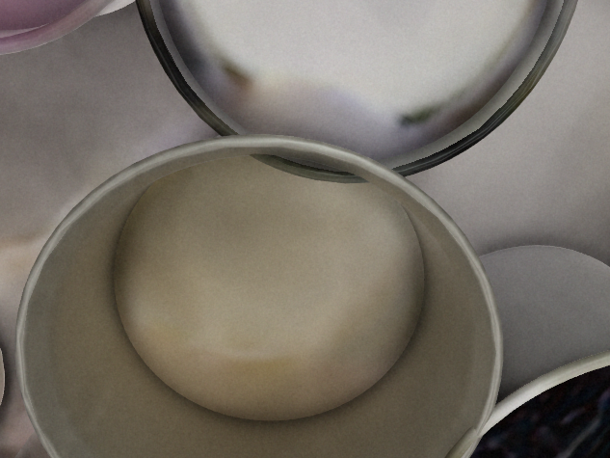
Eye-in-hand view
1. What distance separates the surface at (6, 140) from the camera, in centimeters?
Somewhere near 26 centimeters.
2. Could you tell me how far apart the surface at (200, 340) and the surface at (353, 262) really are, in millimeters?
Around 78 millimeters, point to point.
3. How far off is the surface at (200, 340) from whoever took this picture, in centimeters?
About 25 centimeters from the camera.
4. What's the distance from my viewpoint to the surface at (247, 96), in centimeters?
Maybe 17 centimeters.
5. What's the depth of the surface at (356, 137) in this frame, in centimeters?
The camera is 17 centimeters from the surface at (356, 137).
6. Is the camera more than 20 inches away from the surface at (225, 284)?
No
